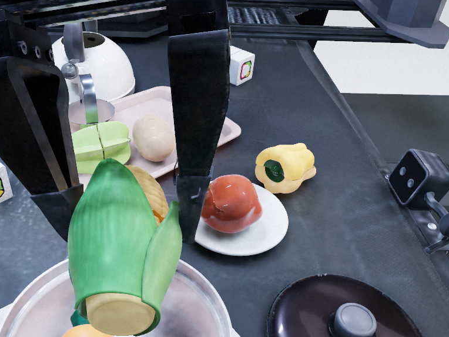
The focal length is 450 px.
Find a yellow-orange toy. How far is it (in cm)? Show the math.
Position in the image: (278, 163)
Opposite edges: (255, 173), (313, 164)
Apparent span = sqrt((313 - 255)^2 + (173 - 164)^2) = 59 px
True span ≈ 5.9 cm
Depth = focal length * true span / apparent span = 450 * 5.9 / 59 = 45.0 cm
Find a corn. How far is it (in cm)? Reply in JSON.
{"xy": [115, 292], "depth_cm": 14.6}
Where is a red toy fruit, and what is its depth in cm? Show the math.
Position in the image: (229, 213)
Opposite edges: (226, 232), (242, 175)
Apparent span = sqrt((242 - 226)^2 + (232 - 175)^2) = 59 px
True span ≈ 5.1 cm
Depth = focal length * true span / apparent span = 450 * 5.1 / 59 = 38.9 cm
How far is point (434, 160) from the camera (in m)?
0.430
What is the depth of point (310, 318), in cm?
32.2
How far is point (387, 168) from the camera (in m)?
0.497
